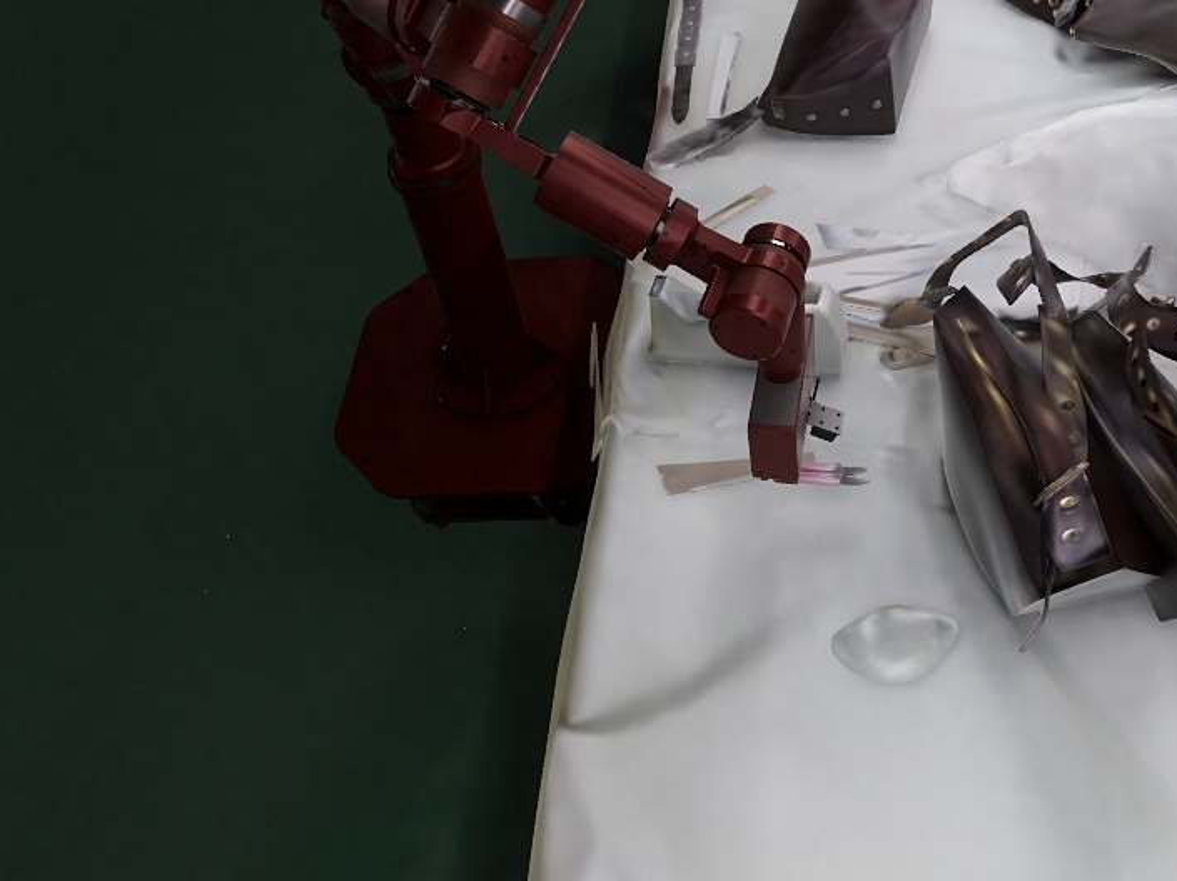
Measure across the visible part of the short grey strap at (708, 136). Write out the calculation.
Actual size ≈ 16.9 cm
Endpoints: (651, 166), (762, 110)
Size in the image = √((762 − 651)² + (166 − 110)²) = 124 px
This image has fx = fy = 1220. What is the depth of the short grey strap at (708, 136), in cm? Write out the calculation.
Depth = focal length × actual size ÷ size in the image = 1220 × 16.9 ÷ 124 = 166.3 cm
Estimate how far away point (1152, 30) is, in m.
1.612
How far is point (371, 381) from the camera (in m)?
2.220
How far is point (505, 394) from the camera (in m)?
2.142
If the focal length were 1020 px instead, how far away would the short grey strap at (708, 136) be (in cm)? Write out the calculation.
Depth = focal length × actual size ÷ size in the image = 1020 × 16.9 ÷ 124 = 139.0 cm
